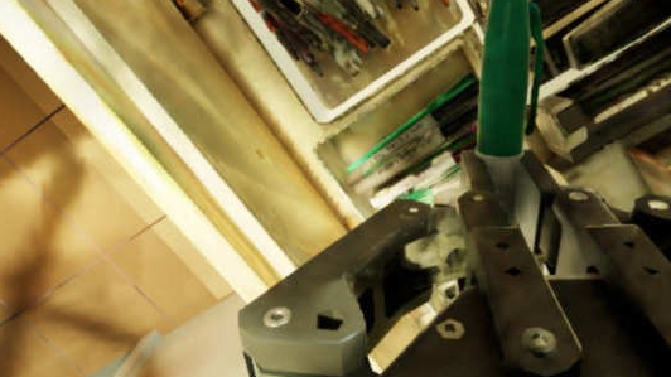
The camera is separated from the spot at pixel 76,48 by 11 inches.
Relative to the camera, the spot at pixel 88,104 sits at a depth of 11 inches.
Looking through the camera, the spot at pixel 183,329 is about 55 inches away.
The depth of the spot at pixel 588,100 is 13 inches.
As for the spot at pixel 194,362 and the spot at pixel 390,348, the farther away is the spot at pixel 194,362.
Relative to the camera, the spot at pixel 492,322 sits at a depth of 3 inches.
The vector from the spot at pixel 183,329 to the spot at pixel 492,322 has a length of 57 inches.
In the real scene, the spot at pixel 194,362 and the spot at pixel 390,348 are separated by 34 inches, point to point.
